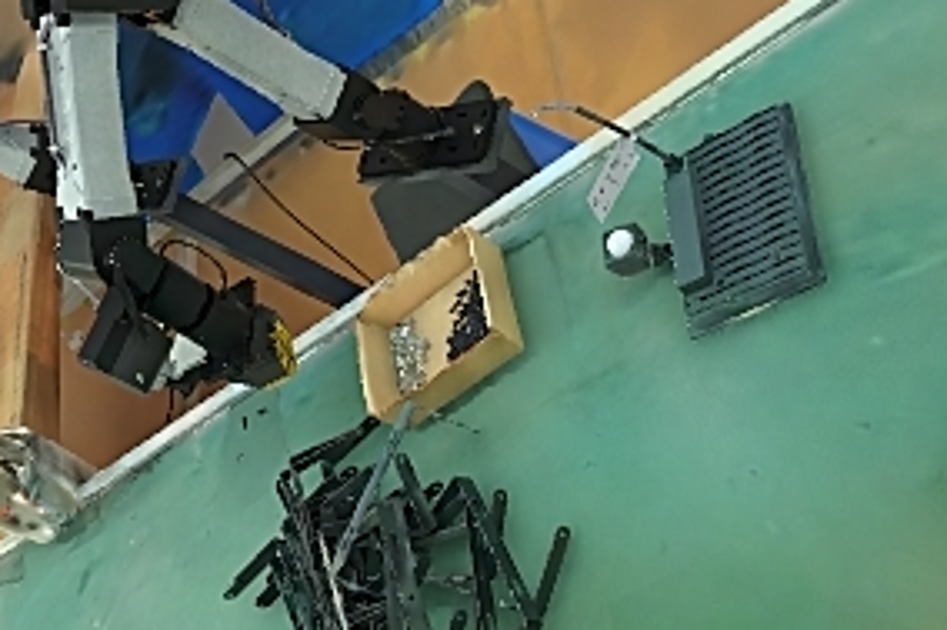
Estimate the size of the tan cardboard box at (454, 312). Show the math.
Real size ≈ 17.5 cm
Endpoints: (363, 377), (506, 276)
Apparent size = √((506 − 363)² + (377 − 276)²) = 175 px
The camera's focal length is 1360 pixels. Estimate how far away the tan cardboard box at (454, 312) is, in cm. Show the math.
Distance = focal length × real size / apparent size = 1360 × 17.5 / 175 = 136.0 cm
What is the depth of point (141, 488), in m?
1.655
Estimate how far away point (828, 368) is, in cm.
104.2
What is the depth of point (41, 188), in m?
1.850
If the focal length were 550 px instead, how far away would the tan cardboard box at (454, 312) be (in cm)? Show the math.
Distance = focal length × real size / apparent size = 550 × 17.5 / 175 = 55.0 cm
